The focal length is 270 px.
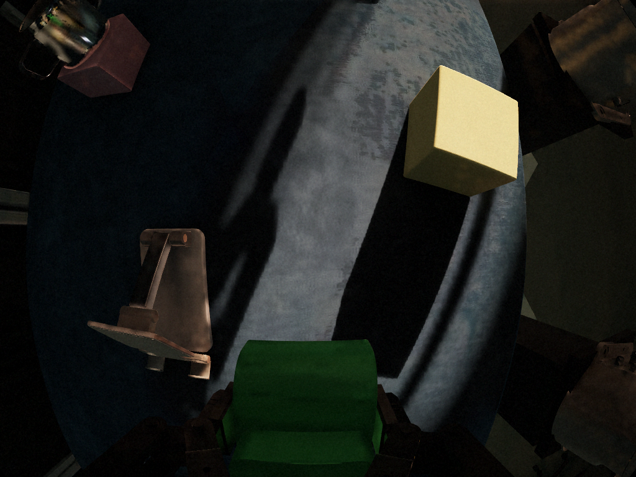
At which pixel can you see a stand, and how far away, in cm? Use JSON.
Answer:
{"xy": [176, 287], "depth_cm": 21.2}

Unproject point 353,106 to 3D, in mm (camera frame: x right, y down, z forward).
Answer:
(32, -119, 222)

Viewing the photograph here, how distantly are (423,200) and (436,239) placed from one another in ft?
0.12

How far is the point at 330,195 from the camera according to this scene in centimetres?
22.2

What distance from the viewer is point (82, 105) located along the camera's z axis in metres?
0.22

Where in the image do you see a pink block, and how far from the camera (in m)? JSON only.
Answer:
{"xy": [112, 58], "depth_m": 0.173}

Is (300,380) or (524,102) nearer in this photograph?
(300,380)

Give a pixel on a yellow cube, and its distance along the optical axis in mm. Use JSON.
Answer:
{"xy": [460, 145], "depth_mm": 152}

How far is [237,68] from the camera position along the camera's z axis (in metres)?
0.22

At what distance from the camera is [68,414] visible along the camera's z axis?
0.714ft

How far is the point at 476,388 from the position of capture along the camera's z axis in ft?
0.72

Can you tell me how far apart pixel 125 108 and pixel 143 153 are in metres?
0.07

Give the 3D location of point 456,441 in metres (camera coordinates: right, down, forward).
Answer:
(0.050, 0.073, 0.069)

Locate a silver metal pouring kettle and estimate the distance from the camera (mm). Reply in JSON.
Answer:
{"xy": [81, 48], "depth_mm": 140}

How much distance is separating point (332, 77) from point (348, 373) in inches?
9.43

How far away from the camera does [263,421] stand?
0.10 metres

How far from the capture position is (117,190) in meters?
0.22

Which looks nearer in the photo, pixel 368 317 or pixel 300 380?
pixel 300 380

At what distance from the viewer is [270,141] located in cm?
22.2

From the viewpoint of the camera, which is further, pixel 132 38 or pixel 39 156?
pixel 39 156

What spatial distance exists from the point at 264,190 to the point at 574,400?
450 mm
